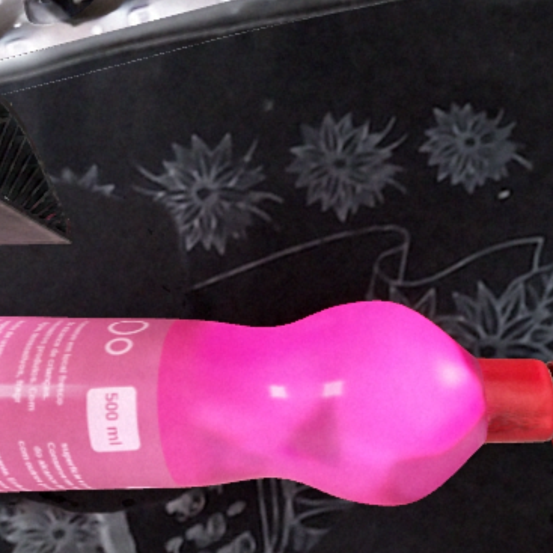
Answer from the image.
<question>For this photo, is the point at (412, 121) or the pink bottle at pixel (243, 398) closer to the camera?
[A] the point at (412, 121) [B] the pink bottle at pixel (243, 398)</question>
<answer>[B] the pink bottle at pixel (243, 398)</answer>
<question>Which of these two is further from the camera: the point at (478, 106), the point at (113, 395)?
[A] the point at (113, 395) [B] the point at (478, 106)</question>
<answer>[B] the point at (478, 106)</answer>
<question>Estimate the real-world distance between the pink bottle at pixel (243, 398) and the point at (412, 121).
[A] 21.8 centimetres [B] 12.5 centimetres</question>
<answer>[B] 12.5 centimetres</answer>
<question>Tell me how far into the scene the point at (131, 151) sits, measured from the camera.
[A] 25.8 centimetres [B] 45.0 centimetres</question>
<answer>[A] 25.8 centimetres</answer>
